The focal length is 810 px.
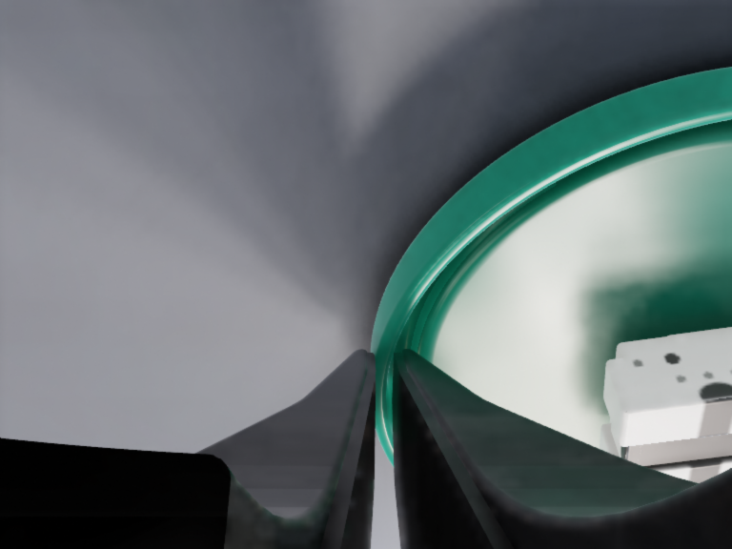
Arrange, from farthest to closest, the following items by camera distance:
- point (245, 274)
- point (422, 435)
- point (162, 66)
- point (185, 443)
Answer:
point (185, 443) → point (245, 274) → point (162, 66) → point (422, 435)

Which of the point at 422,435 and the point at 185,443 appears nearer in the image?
the point at 422,435

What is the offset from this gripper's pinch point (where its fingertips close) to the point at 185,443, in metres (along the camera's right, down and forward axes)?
(-0.034, 0.015, 0.026)

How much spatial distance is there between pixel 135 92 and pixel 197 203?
0.057ft

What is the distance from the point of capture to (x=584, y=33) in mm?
95

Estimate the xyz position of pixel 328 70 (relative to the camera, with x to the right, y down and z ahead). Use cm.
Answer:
(-0.5, -2.5, 9.7)

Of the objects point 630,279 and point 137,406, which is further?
point 137,406

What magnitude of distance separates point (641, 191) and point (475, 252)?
0.021m

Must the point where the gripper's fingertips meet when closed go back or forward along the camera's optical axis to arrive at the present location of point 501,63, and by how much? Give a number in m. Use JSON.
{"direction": "back", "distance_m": 0.019}

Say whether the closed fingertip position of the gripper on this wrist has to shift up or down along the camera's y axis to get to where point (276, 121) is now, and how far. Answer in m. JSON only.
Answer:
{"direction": "up", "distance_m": 0.033}

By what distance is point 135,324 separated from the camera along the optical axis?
0.406 feet

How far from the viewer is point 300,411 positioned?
2.77 inches

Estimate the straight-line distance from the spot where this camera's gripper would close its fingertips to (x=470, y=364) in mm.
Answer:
13

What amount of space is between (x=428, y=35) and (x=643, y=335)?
52 millimetres

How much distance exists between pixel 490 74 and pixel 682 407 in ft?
0.158

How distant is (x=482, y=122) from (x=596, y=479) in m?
0.062

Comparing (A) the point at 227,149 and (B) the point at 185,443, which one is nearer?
(A) the point at 227,149

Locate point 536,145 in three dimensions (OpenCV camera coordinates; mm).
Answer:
(19, -15, 93)

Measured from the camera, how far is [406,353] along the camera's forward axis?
10.7cm

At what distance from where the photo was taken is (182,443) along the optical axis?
0.142 m

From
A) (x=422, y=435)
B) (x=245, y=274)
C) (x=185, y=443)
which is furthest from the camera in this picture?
(x=185, y=443)

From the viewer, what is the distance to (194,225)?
0.112 m

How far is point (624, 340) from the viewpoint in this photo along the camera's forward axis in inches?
4.52

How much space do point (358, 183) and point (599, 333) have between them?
0.130ft

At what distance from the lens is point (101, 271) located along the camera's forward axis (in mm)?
117

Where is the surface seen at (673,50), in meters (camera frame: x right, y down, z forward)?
(0.036, -0.027, 0.096)

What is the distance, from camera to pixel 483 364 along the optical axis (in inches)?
4.60
